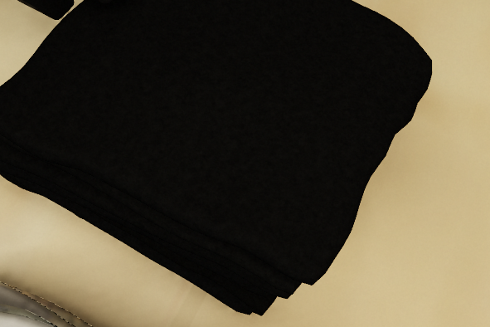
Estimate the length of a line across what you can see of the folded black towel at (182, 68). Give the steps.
Physical size ≈ 16.3 cm
Opposite edges: (72, 9), (373, 172)
Size in pixels = sqrt((373 - 72)^2 + (172 - 9)^2) = 342 px
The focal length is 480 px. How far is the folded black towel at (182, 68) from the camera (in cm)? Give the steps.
Distance = focal length * physical size / size in pixels = 480 * 16.3 / 342 = 22.9 cm
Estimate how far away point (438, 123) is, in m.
0.334
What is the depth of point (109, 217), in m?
0.238
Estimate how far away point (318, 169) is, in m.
0.200
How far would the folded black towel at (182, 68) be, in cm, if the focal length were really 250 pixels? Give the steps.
Distance = focal length * physical size / size in pixels = 250 * 16.3 / 342 = 11.9 cm
